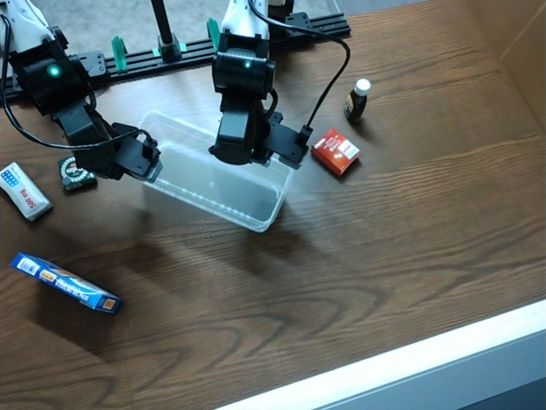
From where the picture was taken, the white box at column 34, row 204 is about 0.800 m away.
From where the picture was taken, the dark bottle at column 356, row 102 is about 0.872 m away.
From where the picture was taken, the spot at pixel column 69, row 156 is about 0.873 m away.
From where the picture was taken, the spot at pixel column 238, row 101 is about 0.578 m away.
